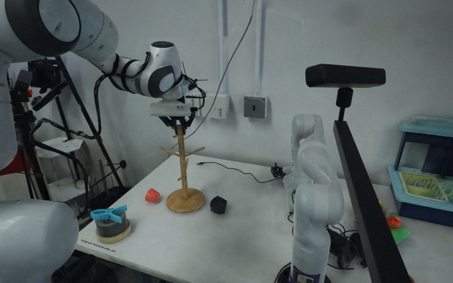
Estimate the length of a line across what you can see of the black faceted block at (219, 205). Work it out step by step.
Physical size ~ 7.1 cm
Endpoints: (210, 201), (226, 209)
Size in the image = sqrt((226 - 210)**2 + (209 - 201)**2) = 18 px
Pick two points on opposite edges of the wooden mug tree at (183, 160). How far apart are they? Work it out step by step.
Physical size ~ 35.9 cm
Endpoints: (179, 124), (190, 212)
Size in the image = sqrt((190 - 179)**2 + (212 - 124)**2) = 89 px
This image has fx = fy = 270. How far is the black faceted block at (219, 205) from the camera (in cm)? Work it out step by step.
Distance from the camera = focal length * physical size / size in the image = 270 * 7.1 / 18 = 106.5 cm
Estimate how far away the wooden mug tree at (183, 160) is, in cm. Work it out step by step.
Distance from the camera = focal length * physical size / size in the image = 270 * 35.9 / 89 = 108.9 cm
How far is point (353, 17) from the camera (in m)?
1.083
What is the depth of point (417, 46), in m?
1.050
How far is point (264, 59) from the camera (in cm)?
125.8
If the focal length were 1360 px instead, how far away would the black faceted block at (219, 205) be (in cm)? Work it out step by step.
Distance from the camera = focal length * physical size / size in the image = 1360 * 7.1 / 18 = 536.4 cm
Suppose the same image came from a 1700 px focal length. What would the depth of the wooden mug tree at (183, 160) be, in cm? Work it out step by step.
Distance from the camera = focal length * physical size / size in the image = 1700 * 35.9 / 89 = 685.7 cm
